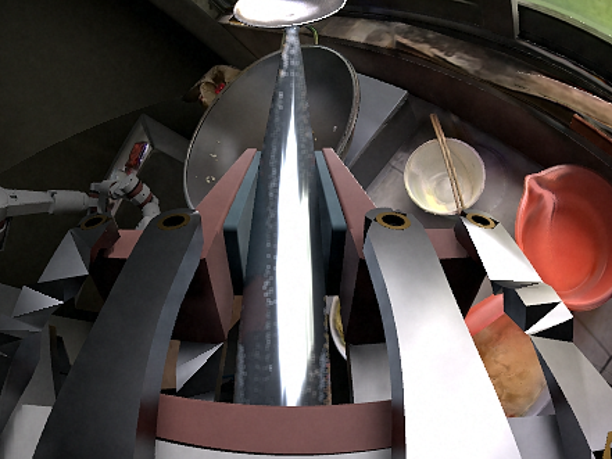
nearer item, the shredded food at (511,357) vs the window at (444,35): the shredded food
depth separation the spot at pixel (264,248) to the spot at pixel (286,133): 2.8 centimeters
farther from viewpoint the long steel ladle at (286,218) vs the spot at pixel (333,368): the spot at pixel (333,368)
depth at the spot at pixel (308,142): 9.3 centimeters
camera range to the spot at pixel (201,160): 52.7 centimeters
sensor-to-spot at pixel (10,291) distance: 28.2 centimeters
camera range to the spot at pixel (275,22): 26.0 centimeters
